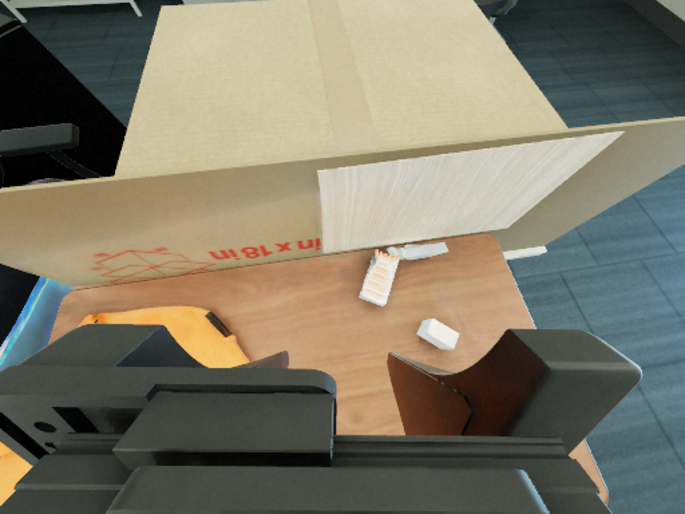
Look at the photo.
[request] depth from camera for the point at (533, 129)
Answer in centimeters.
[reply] 25 centimetres
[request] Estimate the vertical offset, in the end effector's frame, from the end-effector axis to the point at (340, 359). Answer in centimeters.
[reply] 11 centimetres down
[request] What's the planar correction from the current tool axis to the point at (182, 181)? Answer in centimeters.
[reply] 13 centimetres left, 11 centimetres up
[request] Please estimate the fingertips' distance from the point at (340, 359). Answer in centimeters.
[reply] 14 centimetres
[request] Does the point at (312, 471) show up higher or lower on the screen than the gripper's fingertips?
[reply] Lower
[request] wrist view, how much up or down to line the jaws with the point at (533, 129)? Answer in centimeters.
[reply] 16 centimetres up
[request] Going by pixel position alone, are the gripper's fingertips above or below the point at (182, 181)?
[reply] Below
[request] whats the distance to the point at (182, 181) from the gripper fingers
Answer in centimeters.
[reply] 19 centimetres
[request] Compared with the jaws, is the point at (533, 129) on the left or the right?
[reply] Right
